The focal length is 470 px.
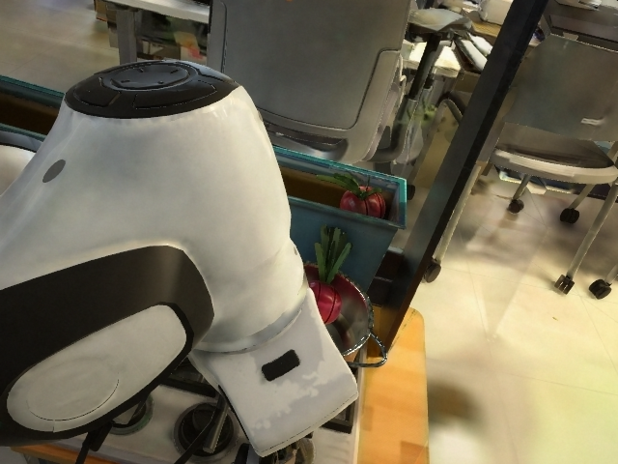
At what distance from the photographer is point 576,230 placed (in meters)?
1.989

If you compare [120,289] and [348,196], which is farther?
[348,196]

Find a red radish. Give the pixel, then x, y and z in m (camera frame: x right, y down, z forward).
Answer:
[333,257], at (0.027, 0.028, 0.513)

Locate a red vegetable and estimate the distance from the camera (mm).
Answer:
[373,201], 521 mm

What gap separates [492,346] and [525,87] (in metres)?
0.736

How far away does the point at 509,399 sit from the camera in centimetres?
126.3

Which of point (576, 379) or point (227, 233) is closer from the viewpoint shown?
point (227, 233)

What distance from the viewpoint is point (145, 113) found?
0.173 metres

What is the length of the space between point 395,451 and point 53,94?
0.566 metres

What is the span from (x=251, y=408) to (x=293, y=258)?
0.082 m

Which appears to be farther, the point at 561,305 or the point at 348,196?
the point at 561,305

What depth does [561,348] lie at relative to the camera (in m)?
1.445

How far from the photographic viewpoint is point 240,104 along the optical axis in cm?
19.7

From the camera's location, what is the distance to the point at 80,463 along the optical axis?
264 mm

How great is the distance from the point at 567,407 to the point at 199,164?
1416 mm

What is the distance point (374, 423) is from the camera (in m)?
0.505

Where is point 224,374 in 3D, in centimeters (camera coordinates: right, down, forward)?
(-4.5, 7.6, 25.2)

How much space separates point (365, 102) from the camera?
1131 mm

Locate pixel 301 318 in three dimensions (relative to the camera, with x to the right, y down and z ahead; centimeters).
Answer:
(-0.4, 4.9, 26.9)
